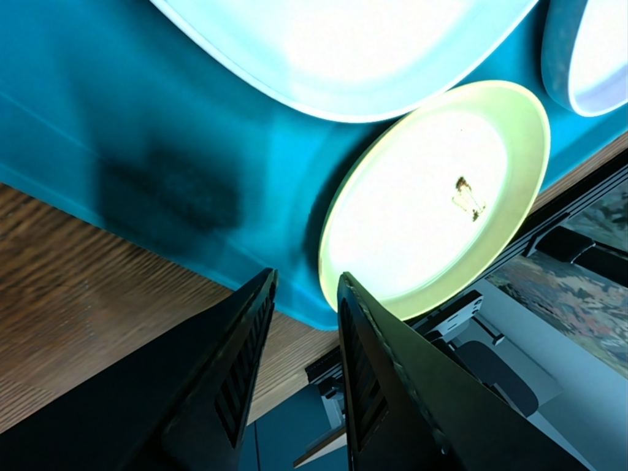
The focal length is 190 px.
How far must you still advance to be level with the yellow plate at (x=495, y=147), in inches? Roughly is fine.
3 in

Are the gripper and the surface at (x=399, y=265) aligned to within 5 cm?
no

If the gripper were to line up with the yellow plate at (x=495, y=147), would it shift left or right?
right

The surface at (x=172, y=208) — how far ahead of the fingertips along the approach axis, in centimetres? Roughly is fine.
1 cm

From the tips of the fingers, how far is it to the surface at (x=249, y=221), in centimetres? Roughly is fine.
5 cm

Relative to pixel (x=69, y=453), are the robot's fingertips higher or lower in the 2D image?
higher

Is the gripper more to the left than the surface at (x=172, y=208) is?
no

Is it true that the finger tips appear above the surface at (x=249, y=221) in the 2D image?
no

